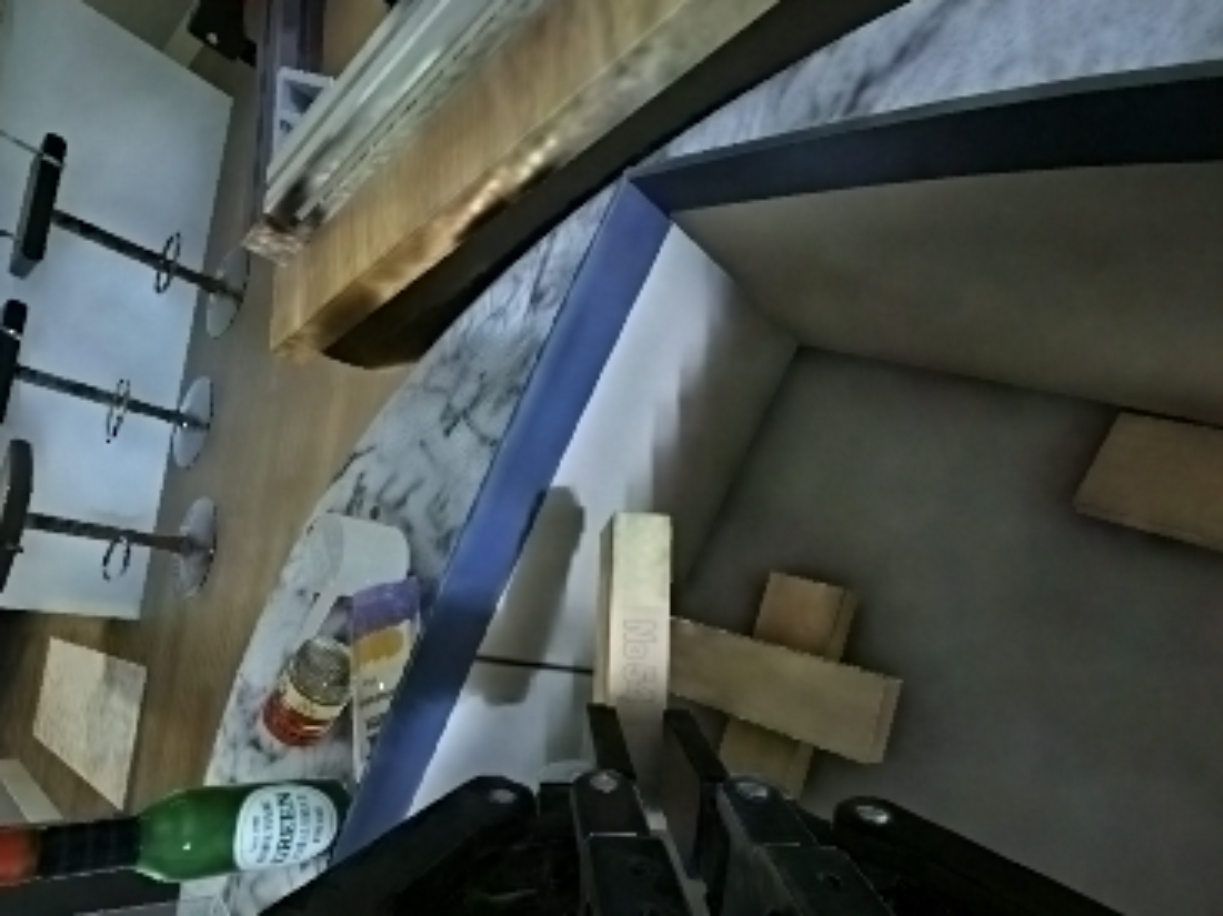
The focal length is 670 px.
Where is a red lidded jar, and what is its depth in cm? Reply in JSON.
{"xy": [321, 697], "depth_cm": 40.2}
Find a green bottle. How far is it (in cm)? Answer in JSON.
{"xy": [171, 841], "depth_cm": 34.2}
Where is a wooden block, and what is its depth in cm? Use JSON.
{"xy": [644, 654], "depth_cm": 16.2}
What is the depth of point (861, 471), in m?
0.232
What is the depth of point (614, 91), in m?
0.292
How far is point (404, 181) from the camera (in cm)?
38.4
